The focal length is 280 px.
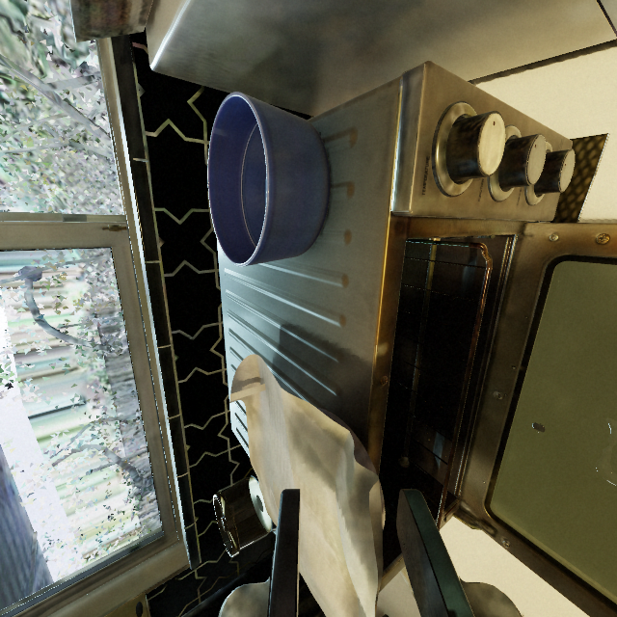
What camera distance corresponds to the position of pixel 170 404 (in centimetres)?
55.8

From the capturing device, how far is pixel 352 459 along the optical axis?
11.2cm

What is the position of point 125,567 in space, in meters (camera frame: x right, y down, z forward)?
(-0.434, 0.615, 0.674)

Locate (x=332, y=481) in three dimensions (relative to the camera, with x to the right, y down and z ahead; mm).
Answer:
(11, 78, 129)

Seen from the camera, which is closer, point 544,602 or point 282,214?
point 282,214

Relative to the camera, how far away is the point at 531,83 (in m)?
0.290

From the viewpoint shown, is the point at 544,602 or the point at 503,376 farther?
the point at 544,602

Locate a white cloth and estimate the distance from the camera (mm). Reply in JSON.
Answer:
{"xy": [271, 412], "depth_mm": 197}

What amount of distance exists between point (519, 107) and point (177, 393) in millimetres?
669

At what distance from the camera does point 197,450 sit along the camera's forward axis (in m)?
0.625

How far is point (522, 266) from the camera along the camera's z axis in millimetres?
263

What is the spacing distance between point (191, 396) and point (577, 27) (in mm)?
698

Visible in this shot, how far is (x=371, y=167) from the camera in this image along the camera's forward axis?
160 mm

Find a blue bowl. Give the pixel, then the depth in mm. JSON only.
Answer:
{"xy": [281, 211], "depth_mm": 166}

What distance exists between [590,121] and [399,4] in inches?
8.14

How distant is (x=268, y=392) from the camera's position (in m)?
0.193

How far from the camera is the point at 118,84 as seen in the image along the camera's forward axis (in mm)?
393

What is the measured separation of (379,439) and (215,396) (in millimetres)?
489

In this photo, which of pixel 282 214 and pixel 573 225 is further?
pixel 573 225
